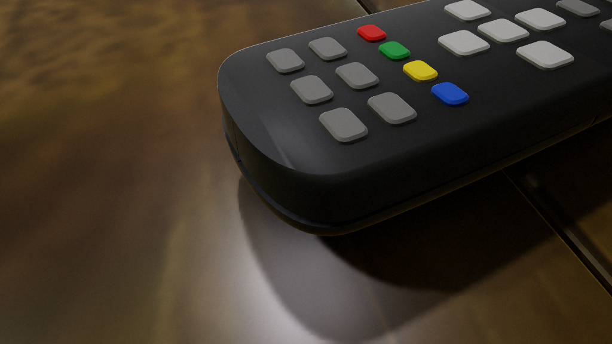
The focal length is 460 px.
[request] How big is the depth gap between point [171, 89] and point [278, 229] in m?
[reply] 0.047
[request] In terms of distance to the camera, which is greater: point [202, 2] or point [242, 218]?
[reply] point [202, 2]
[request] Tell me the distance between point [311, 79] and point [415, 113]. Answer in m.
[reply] 0.024
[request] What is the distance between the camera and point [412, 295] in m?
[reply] 0.092
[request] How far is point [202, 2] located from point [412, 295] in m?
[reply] 0.163
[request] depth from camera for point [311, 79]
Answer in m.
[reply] 0.099
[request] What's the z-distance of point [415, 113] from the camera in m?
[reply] 0.089
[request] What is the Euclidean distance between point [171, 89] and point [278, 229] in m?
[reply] 0.074
